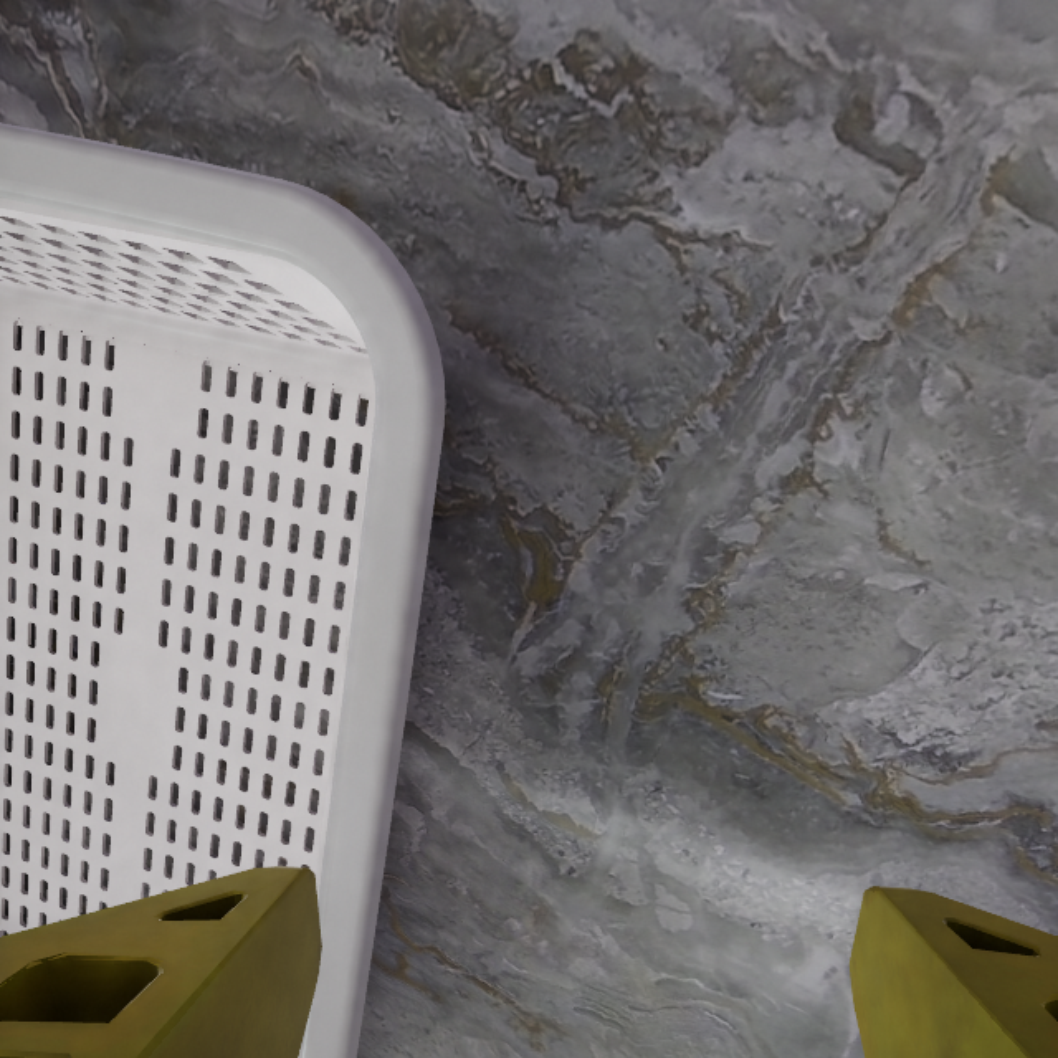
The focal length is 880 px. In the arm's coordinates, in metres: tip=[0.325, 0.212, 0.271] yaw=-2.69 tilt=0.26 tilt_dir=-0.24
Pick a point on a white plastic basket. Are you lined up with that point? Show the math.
White plastic basket: at (104, 194)
Where the gripper would land: (700, 547)
Error right in the picture: about -0.106 m
Error up in the picture: about 0.082 m
Picture right, in the arm's axes = (cos(yaw), sin(yaw)) = (cos(-2.69), sin(-2.69)) = (-0.900, -0.436)
Picture up, in the arm's axes = (-sin(yaw), cos(yaw)) = (0.436, -0.900)
Move = error right * picture right + error up * picture up = -0.106 * (-0.900, -0.436) + 0.082 * (0.436, -0.900) = (0.131, -0.028) m
Target = tip + move = (0.325, 0.212) + (0.131, -0.028) = (0.456, 0.184) m
Length of the move = sqrt(0.131^2 + (-0.028)^2) = 0.134 m
Lined up (within 0.02 m)? 0.134 >= 0.02, so no
